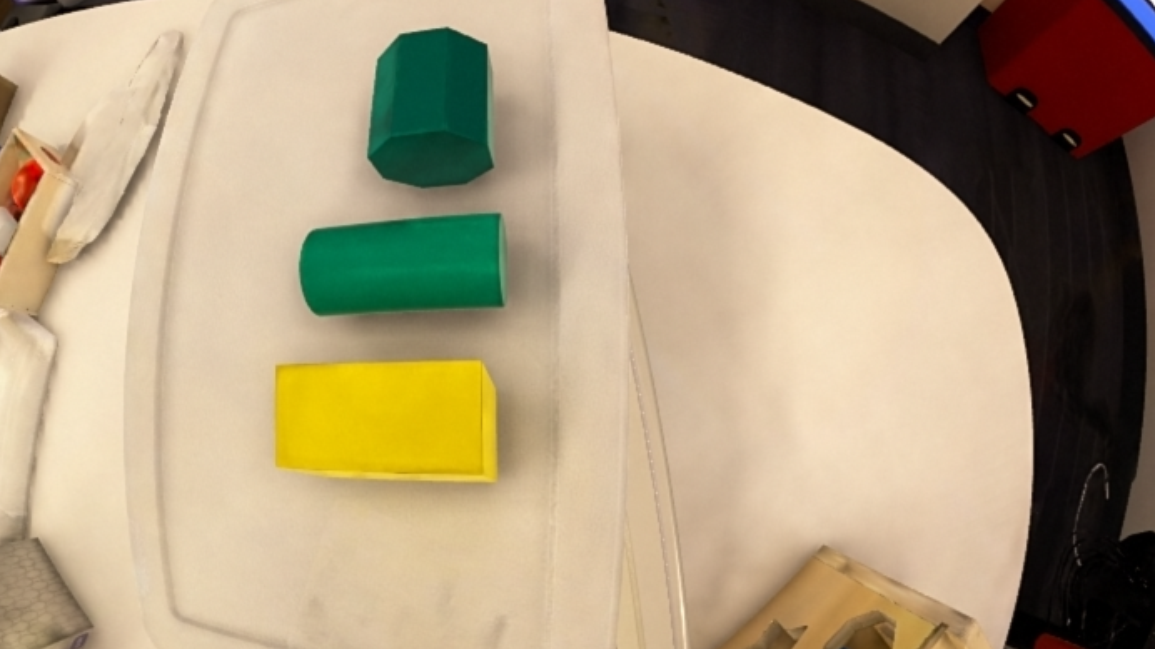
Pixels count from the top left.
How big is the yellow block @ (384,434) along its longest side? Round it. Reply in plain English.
Approximately 6 cm.
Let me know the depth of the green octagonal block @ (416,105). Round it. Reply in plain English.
13 cm from the camera.
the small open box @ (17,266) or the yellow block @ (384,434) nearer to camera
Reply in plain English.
The yellow block is in front.
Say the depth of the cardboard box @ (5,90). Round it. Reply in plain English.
Approximately 35 cm.
